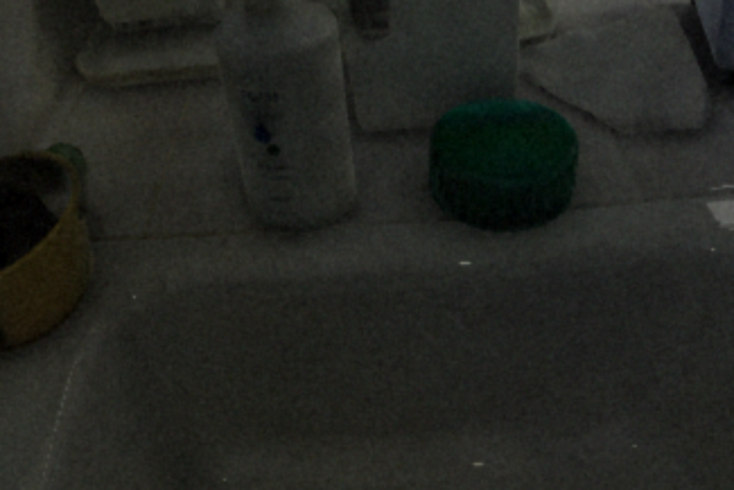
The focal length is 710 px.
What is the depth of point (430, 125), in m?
0.52
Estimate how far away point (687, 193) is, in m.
0.44
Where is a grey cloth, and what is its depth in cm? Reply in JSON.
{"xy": [653, 66], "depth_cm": 50.2}
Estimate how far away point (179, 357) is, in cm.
44.7
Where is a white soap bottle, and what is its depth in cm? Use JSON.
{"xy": [267, 80], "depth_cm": 37.6}
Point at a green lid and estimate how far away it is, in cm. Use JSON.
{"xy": [516, 154], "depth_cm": 42.5}
